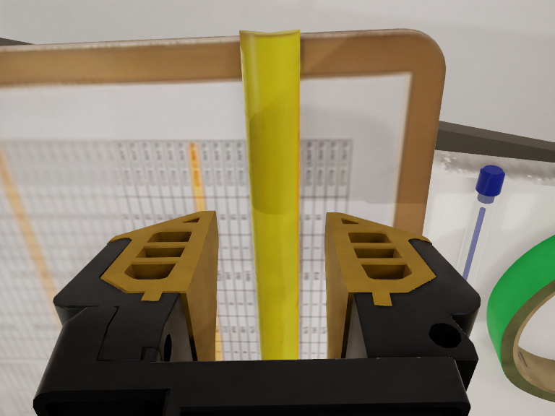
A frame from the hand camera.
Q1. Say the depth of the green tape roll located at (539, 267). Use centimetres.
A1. 18.7 centimetres

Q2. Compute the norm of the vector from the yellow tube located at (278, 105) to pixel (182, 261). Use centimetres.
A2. 5.9 centimetres

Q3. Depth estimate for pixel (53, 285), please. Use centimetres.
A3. 20.8 centimetres

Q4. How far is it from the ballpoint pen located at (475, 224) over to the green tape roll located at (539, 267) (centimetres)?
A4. 3.1 centimetres

